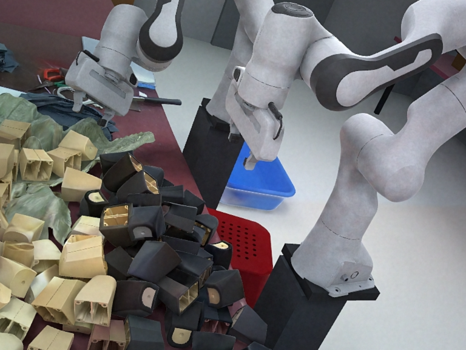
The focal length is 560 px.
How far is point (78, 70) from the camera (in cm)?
125.9
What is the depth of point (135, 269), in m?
0.98
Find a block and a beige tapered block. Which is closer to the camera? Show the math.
Block: pixel (60, 299), depth: about 89.4 cm
Beige tapered block: pixel (76, 139), depth: about 132.0 cm
Comparison: 89.4 < 132.0
Answer: block
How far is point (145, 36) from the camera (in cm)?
128.9
